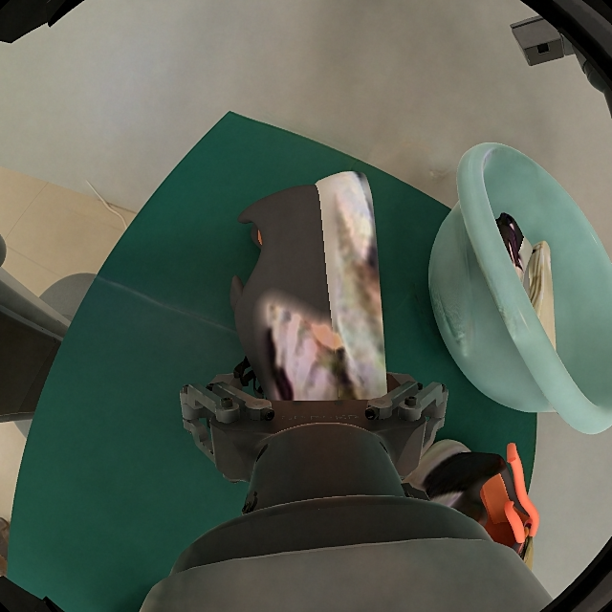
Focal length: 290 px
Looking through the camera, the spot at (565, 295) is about 35 centimetres away.
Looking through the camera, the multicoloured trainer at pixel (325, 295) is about 19 centimetres away.
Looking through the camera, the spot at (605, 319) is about 27 centimetres away.
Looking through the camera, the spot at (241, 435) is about 10 centimetres away.
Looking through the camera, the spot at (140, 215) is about 28 centimetres away.
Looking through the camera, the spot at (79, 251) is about 93 centimetres away.
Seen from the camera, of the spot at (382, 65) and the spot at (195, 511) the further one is the spot at (382, 65).
